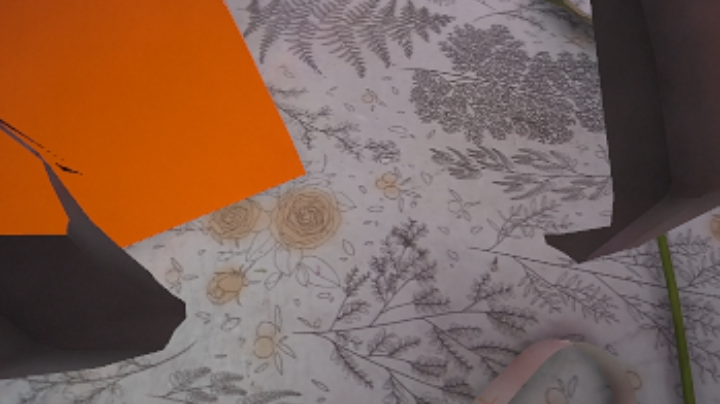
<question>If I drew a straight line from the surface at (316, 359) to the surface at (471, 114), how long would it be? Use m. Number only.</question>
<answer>0.174</answer>
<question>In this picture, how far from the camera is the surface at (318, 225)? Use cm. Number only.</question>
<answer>21.5</answer>
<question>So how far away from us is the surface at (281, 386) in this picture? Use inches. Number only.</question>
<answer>7.0</answer>
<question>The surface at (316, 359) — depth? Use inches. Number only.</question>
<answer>7.2</answer>
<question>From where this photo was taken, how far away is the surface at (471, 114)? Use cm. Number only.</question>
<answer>24.6</answer>
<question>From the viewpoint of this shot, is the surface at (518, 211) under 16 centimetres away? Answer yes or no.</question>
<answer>No</answer>
